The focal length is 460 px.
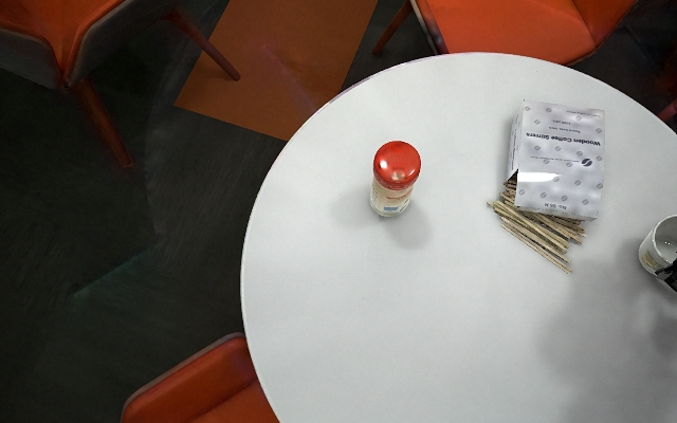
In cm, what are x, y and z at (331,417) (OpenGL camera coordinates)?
(-1.1, -33.9, -76.4)

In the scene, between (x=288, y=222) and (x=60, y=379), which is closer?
(x=288, y=222)

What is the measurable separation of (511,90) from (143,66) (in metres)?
1.55

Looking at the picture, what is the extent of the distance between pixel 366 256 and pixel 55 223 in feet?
4.56

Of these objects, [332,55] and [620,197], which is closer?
[620,197]

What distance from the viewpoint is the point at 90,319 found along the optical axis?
158.4cm

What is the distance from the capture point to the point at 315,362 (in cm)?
79.2

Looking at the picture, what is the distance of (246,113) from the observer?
71.49 inches

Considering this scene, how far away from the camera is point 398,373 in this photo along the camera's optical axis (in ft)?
2.56

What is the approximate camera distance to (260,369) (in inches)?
31.19

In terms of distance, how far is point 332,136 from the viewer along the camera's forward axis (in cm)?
92.8

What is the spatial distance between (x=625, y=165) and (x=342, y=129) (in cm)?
54.7

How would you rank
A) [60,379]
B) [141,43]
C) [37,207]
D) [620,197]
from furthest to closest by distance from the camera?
[141,43]
[37,207]
[60,379]
[620,197]

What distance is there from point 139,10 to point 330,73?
755 mm

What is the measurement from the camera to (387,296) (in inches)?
32.38

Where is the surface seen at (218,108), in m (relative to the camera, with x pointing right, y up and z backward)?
(-0.474, 0.407, -1.830)

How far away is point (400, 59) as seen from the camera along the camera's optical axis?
1.86 m

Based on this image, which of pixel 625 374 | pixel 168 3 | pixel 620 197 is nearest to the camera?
pixel 625 374

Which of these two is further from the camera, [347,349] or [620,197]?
[620,197]

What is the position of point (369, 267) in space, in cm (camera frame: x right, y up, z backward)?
(5.7, -10.1, -84.1)

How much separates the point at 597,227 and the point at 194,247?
1.27 meters

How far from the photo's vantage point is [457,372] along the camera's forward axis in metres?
0.78

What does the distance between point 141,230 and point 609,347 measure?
148.6 cm
